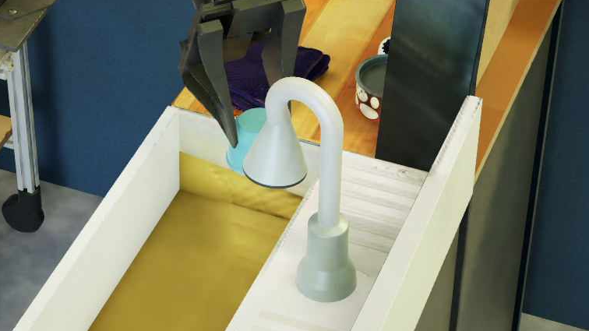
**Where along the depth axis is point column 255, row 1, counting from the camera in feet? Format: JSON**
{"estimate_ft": 5.2}

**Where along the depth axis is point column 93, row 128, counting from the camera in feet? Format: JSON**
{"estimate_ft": 7.9}

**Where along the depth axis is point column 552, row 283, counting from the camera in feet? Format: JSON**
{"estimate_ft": 7.5}

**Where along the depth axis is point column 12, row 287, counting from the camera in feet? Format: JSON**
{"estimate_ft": 7.7}

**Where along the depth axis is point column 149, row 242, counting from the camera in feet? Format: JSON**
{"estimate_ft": 5.8}

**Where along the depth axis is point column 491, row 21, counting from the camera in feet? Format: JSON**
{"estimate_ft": 5.9}

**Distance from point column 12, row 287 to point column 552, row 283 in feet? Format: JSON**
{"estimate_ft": 2.1}

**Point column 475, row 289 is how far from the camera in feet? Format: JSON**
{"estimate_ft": 6.3}

